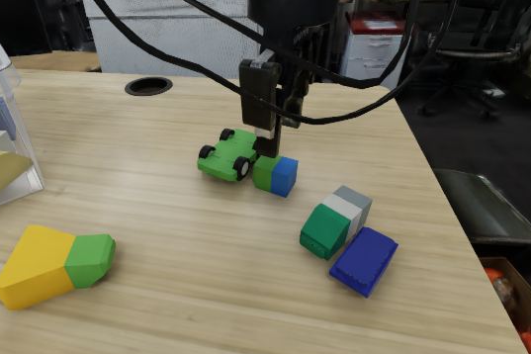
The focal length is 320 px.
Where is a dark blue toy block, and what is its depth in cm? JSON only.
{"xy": [352, 272], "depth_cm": 25.6}
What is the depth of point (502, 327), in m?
0.241
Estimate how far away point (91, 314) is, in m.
0.260
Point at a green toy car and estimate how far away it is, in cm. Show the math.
Location: (231, 143)
Edges: (202, 146), (253, 161)
Size in pixels = √((253 − 202)² + (161 − 146)²) = 53 px
Physical size ≈ 6.6 cm
Distance = focal length × physical size / size in pixels = 320 × 6.6 / 53 = 39.8 cm
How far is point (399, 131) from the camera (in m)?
0.475
